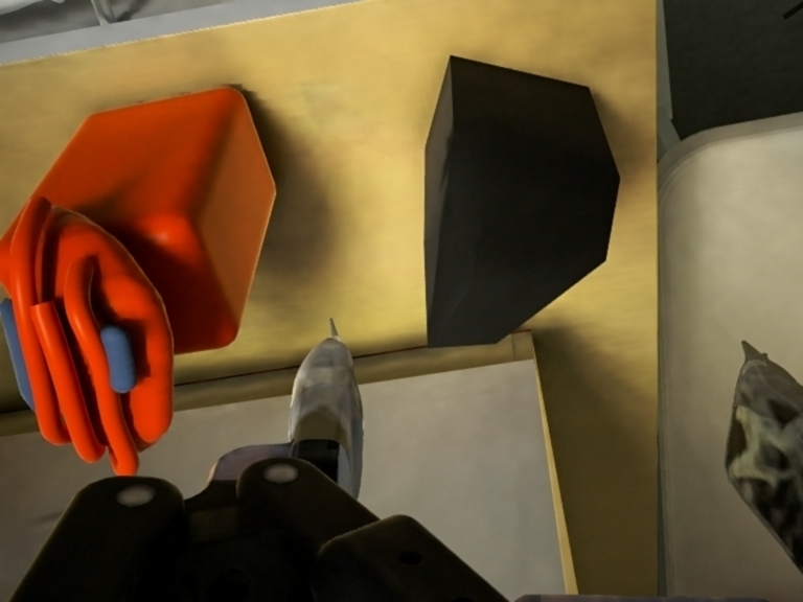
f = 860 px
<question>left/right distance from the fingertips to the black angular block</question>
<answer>Probably 0.018 metres to the right.</answer>
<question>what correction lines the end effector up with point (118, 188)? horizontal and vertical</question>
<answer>Go 0.121 metres to the left and 0.009 metres up.</answer>
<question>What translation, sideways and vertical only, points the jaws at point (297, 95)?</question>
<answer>About 0.066 metres to the left and 0.032 metres up.</answer>
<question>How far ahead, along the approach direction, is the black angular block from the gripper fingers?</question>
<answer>0.112 metres forward.</answer>
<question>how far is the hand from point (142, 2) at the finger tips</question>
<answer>Around 0.357 metres, I'd say.</answer>
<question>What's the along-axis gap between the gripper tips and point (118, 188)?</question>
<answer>That'd be 0.118 metres.</answer>
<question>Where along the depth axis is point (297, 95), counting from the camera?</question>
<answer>I'd estimate 0.355 metres.</answer>
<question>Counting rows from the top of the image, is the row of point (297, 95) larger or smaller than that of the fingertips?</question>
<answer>The row number is smaller for point (297, 95).</answer>
